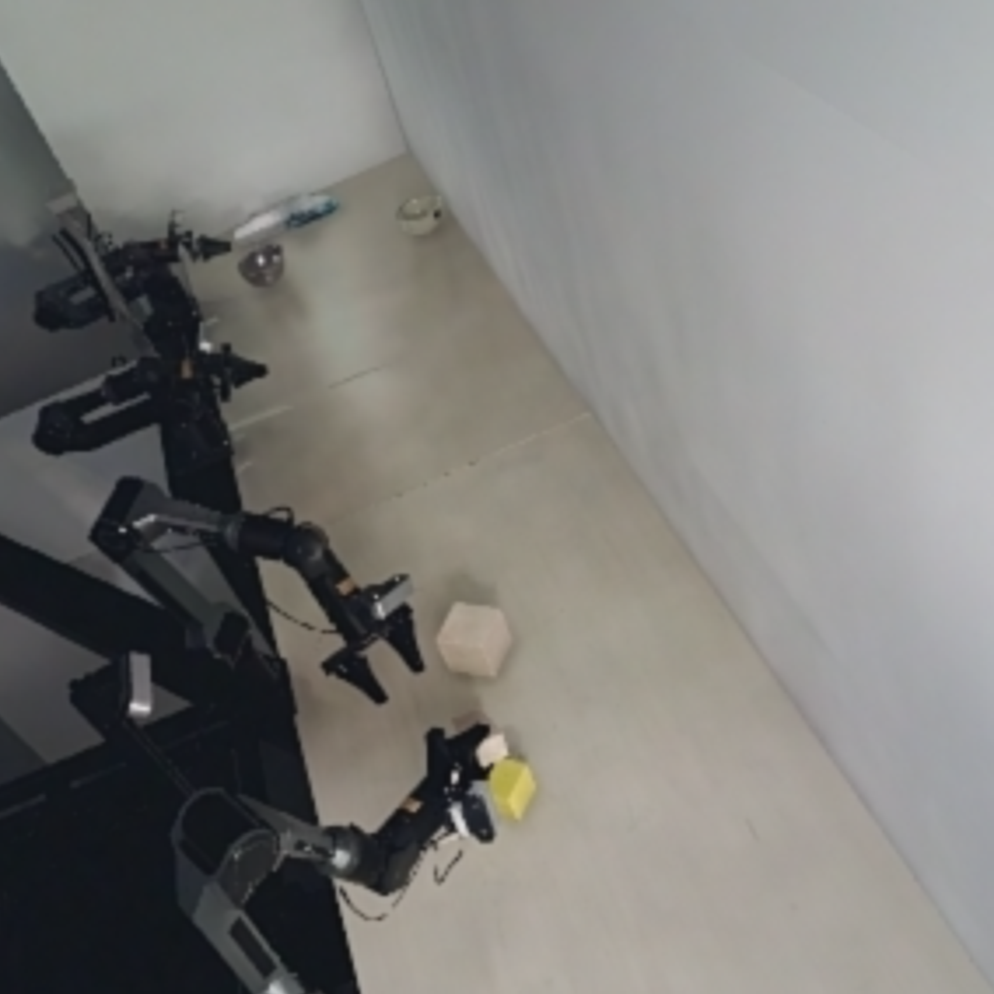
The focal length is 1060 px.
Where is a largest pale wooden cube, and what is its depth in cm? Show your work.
Position in the image: (463, 645)
Opposite edges: (439, 633), (510, 645)
Apparent size = √((510 − 439)² + (645 − 633)²) = 72 px
Actual size ≈ 11.7 cm
Distance from the camera = focal length × actual size / apparent size = 1060 × 11.7 / 72 = 172.2 cm
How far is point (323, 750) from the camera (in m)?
1.671
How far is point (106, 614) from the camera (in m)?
2.089
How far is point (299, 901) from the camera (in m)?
2.093
